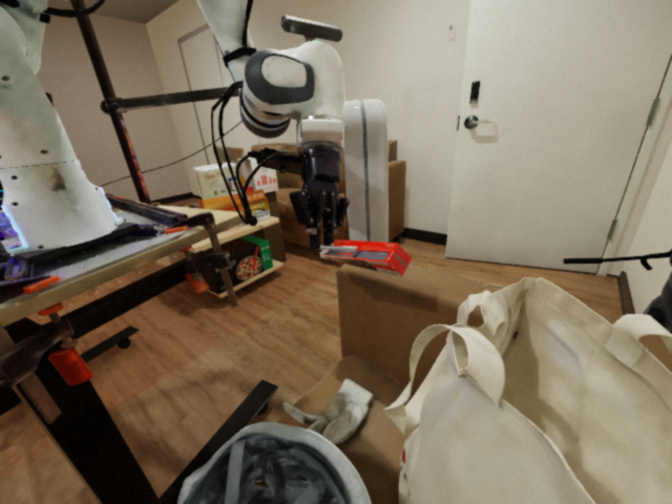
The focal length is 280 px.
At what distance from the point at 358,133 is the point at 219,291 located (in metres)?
1.365

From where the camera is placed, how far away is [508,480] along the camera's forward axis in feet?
0.634

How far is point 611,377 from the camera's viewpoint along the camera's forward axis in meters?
0.299

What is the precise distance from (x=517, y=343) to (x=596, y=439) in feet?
0.441

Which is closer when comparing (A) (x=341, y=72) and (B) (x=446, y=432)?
(B) (x=446, y=432)

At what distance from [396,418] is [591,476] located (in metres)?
0.214

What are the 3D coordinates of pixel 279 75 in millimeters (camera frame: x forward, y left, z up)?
(440, 87, 275)

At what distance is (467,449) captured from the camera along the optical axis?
220 mm

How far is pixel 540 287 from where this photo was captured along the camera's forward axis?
379 millimetres

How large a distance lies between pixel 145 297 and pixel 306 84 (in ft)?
1.832

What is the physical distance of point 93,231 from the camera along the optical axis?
1.768 feet

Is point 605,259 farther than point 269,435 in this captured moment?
Yes

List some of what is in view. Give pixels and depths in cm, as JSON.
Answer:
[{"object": "red box", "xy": [389, 255], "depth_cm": 41.4}]

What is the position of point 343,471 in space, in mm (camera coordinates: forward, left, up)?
(336, -9, -261)

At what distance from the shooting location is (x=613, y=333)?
11.43 inches

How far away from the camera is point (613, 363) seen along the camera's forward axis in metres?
0.299

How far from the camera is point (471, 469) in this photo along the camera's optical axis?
0.215 metres

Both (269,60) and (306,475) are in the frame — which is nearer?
(306,475)
